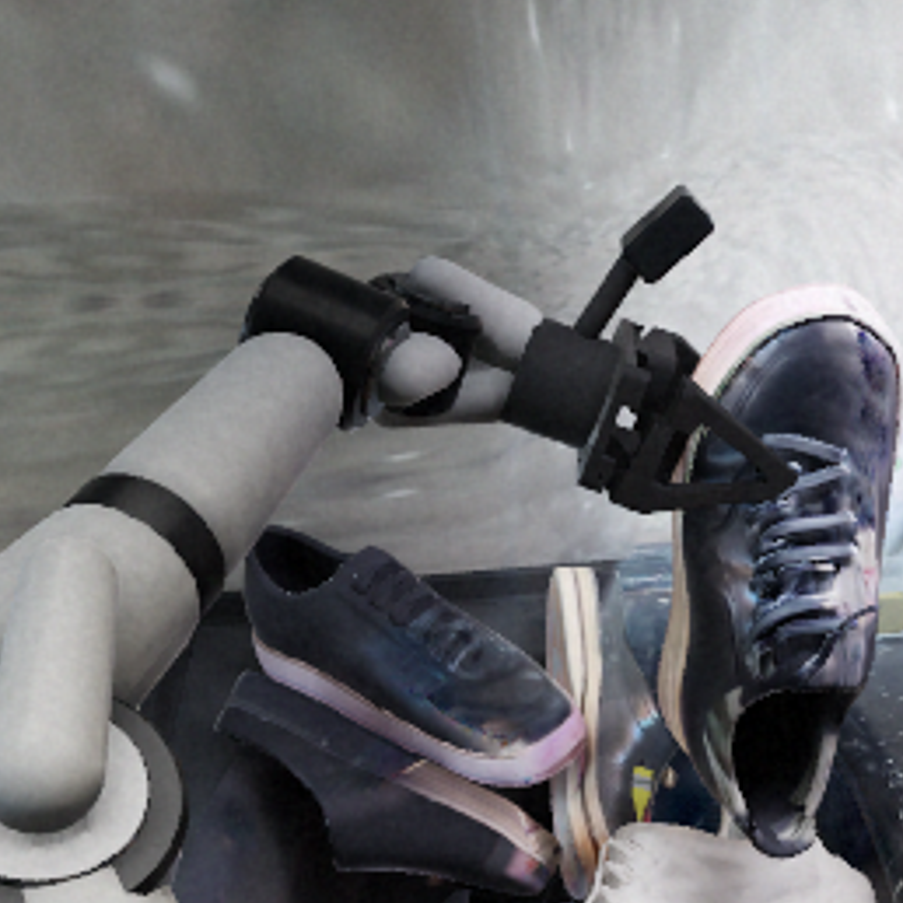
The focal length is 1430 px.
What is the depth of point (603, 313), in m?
0.700
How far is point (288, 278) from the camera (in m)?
0.617
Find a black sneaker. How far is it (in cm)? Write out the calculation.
Position in the image: (792, 600)
Edge pixels: (741, 829), (813, 283)
Span in the image = sqrt((813 - 741)^2 + (829 - 283)^2) = 551 px
Actual span ≈ 28.6 cm
Distance = focal length * actual span / span in the image = 1430 * 28.6 / 551 = 74.2 cm
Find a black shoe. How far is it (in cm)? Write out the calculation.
Position in the image: (484, 831)
Edge pixels: (213, 725), (534, 894)
Span in the image = sqrt((534 - 213)^2 + (894 - 725)^2) = 363 px
Actual span ≈ 24.0 cm
Distance = focal length * actual span / span in the image = 1430 * 24.0 / 363 = 94.5 cm
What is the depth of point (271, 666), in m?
1.032
